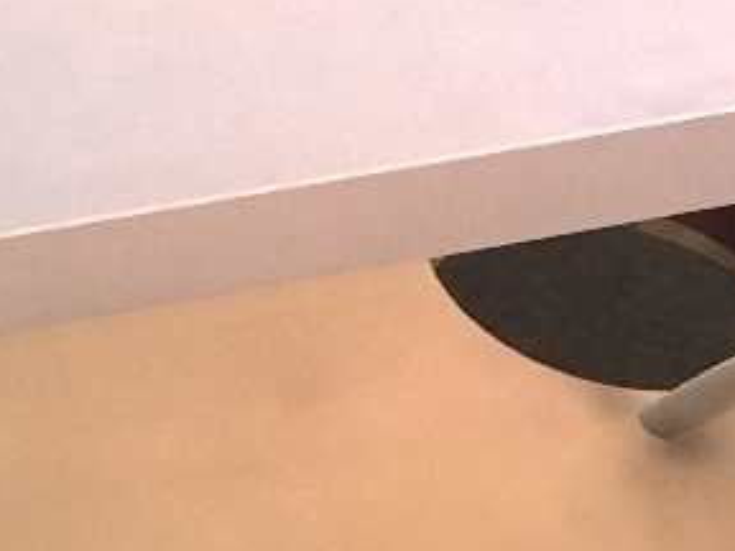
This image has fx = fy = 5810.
- How far from the camera would you say the spot at pixel (562, 450) is?
- 78.8 cm
- what depth is the spot at pixel (292, 452) at
- 78.1 cm
- From this vantage point, how far off is the spot at pixel (703, 14)?
- 83.0 cm
- depth from camera for the spot at pixel (468, 139)
- 80.3 cm
- Can you measure the spot at pixel (292, 452) to the spot at pixel (233, 386)?
- 1.4 cm
